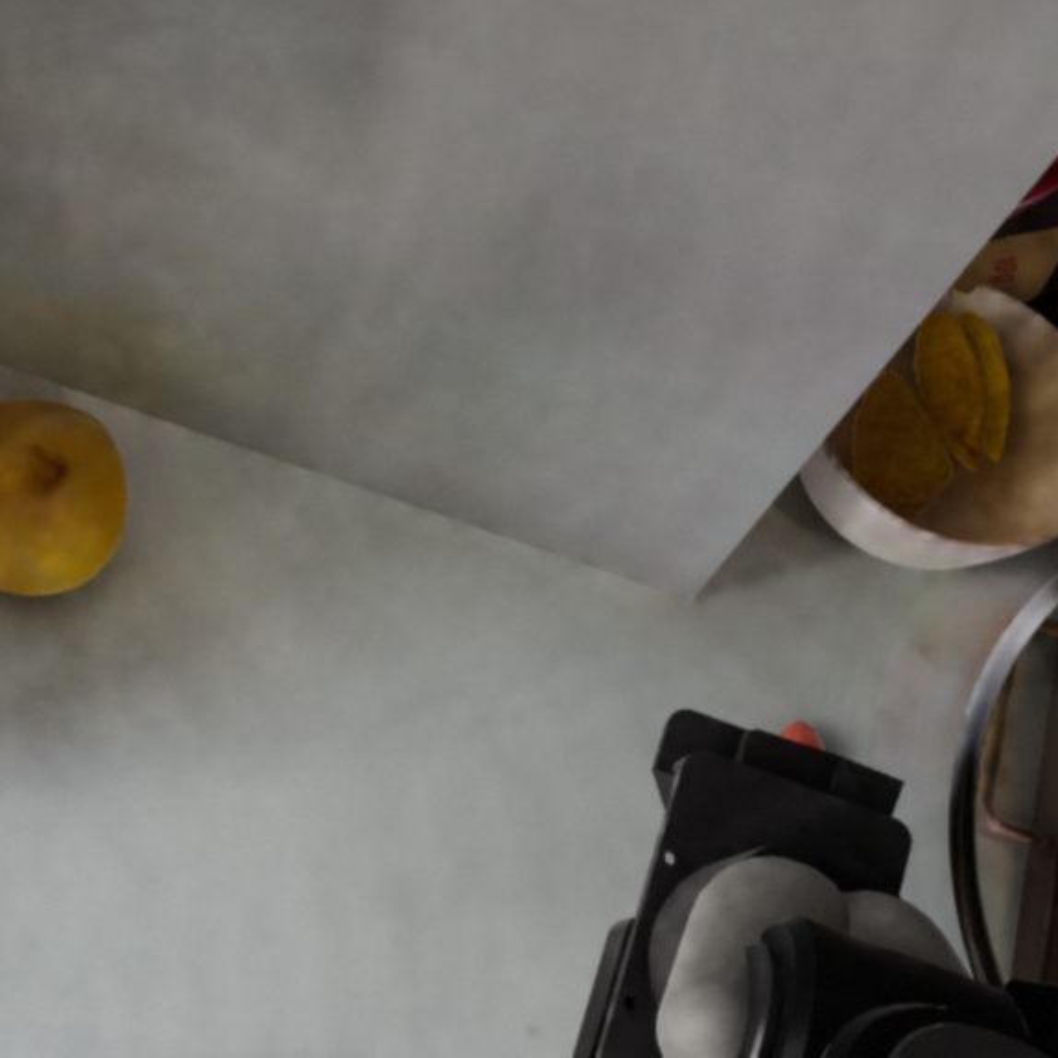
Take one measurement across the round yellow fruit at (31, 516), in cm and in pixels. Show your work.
Real size: about 7.8 cm
Endpoints: (31, 398), (31, 595)
Size in the image = 595 - 398 = 197 px
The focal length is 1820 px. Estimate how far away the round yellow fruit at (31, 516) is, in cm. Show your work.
Distance from the camera = focal length * real size / size in the image = 1820 * 7.8 / 197 = 72.1 cm
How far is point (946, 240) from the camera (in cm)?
54.4
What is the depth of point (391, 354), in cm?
69.5
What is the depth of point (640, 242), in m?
0.59
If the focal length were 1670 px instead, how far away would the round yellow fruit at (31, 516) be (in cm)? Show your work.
Distance from the camera = focal length * real size / size in the image = 1670 * 7.8 / 197 = 66.1 cm
